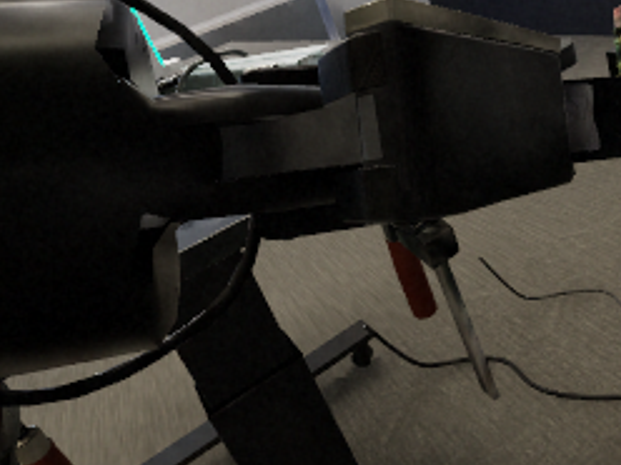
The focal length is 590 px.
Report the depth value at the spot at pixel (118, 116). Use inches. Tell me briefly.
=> The estimated depth of the spot at pixel (118, 116) from the camera is 3.8 inches.
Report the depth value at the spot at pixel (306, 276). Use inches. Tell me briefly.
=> The estimated depth of the spot at pixel (306, 276) from the camera is 79.7 inches.
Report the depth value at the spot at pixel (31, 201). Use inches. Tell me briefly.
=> The estimated depth of the spot at pixel (31, 201) from the camera is 3.8 inches.
